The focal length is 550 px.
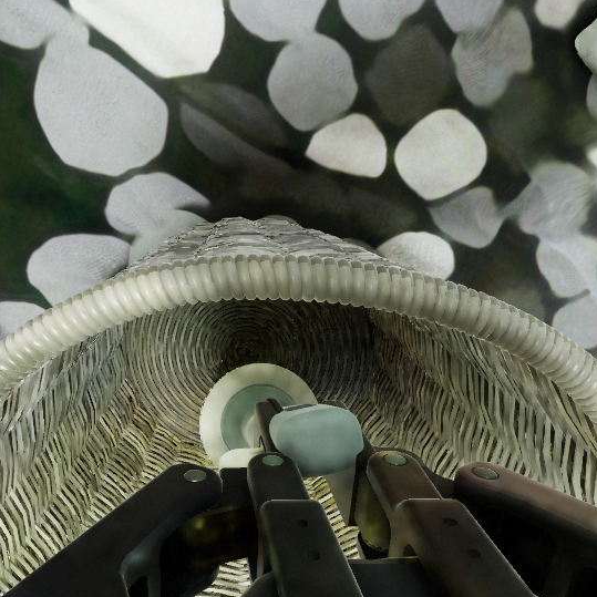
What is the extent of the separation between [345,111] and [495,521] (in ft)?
1.01

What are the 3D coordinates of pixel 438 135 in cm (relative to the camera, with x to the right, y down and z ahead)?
(8.7, -10.2, 40.8)

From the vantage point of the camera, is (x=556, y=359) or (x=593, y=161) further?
(x=593, y=161)

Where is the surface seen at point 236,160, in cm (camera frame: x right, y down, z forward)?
(-4.3, -8.7, 38.0)

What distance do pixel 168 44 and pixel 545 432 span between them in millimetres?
290

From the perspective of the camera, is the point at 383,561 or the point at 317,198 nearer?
the point at 383,561

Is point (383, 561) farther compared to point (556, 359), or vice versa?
point (556, 359)

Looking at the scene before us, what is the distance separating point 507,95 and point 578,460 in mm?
263

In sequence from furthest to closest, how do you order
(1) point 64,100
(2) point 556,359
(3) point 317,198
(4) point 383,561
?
(3) point 317,198 > (1) point 64,100 > (2) point 556,359 > (4) point 383,561

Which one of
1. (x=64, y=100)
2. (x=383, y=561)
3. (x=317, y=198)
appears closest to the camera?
(x=383, y=561)

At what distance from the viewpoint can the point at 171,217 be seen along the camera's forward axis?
407mm

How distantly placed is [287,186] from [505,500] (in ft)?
1.02

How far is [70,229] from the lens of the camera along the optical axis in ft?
1.26

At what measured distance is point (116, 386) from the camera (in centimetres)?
40.1

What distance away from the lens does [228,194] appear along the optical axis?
1.320 ft

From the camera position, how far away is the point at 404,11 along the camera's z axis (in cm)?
37.3

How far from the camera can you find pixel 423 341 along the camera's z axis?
34.8cm

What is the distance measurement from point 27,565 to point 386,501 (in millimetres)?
220

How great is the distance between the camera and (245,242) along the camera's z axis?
21.1cm

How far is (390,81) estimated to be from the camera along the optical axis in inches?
15.24

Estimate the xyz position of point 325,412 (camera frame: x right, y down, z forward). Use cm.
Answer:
(0.6, 2.9, 13.7)

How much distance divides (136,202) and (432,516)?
1.117 feet

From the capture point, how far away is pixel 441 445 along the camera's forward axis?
0.34m
